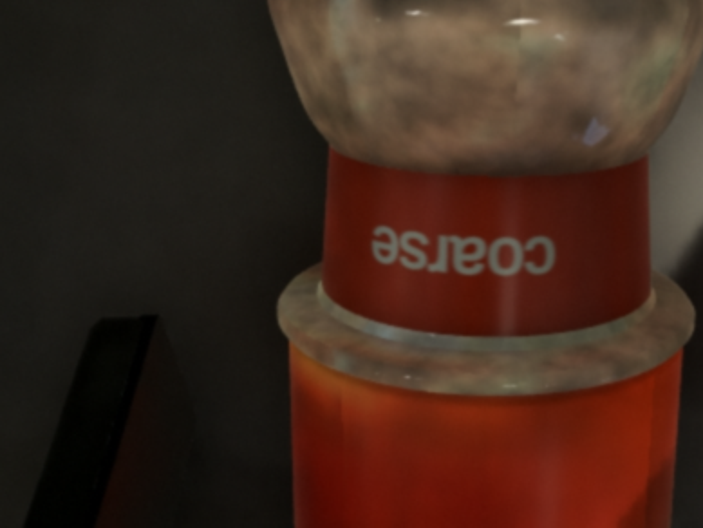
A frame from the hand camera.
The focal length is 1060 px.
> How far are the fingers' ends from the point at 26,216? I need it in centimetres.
The point at 26,216 sits 6.2 cm from the gripper's fingertips.
